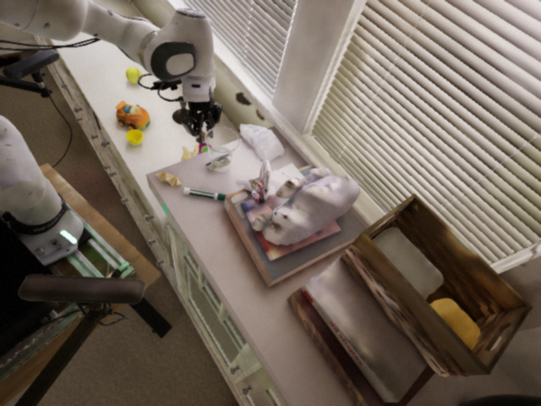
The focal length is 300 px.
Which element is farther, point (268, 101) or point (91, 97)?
point (91, 97)

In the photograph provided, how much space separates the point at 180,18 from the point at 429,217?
68.7 centimetres

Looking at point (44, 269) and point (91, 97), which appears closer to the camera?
point (44, 269)

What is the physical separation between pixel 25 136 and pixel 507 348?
2.72 m

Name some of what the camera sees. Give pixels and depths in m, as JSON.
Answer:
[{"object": "brown open-topped container", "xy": [385, 286], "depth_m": 0.600}, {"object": "clear cup", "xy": [221, 155], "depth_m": 0.811}]

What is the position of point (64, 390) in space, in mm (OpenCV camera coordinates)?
(-943, 858, 1396)

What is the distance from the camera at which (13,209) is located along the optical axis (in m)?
0.63

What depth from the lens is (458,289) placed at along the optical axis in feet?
2.19

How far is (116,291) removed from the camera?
1.545 feet

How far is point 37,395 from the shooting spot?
1.550ft

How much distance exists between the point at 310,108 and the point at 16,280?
0.84 metres

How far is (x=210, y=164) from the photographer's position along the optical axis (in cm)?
87.4

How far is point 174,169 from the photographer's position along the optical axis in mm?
865

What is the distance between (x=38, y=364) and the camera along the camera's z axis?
79.3 centimetres

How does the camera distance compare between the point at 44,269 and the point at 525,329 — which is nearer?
the point at 525,329

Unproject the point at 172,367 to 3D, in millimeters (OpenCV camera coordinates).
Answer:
(-493, 823, 1526)

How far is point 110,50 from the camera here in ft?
4.63

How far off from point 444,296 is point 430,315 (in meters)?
0.19
